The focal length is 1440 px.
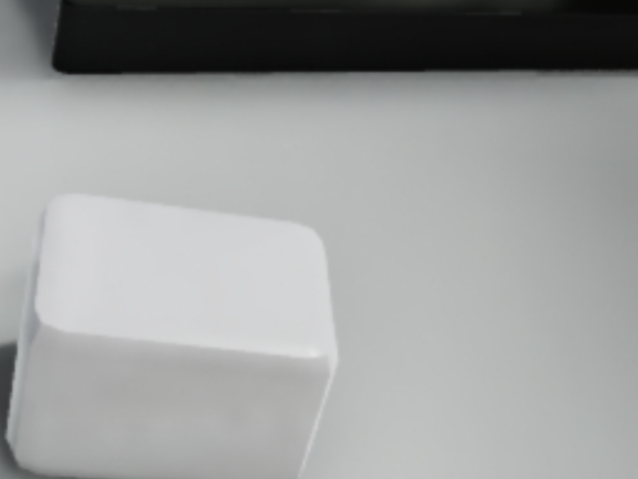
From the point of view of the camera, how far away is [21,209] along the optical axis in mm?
235

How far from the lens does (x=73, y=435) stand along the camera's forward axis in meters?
0.185

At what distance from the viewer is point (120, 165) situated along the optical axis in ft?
0.823

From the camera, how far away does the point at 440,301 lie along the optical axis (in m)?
0.241

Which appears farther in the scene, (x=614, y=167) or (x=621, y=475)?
(x=614, y=167)

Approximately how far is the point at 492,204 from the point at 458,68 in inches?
1.76

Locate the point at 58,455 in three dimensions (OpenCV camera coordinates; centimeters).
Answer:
(-3.3, 2.8, 18.7)

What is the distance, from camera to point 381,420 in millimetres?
216

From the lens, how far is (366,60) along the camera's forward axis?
0.291 metres

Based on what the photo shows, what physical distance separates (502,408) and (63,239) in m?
0.076

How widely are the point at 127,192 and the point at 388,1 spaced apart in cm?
7.1

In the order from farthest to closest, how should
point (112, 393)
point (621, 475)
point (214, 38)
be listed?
point (214, 38)
point (621, 475)
point (112, 393)

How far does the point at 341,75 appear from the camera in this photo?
0.291 m

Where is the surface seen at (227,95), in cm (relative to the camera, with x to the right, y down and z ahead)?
(-1.8, -2.8, 27.6)

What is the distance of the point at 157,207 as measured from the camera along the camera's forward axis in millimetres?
198

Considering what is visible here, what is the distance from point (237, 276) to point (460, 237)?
3.03 inches
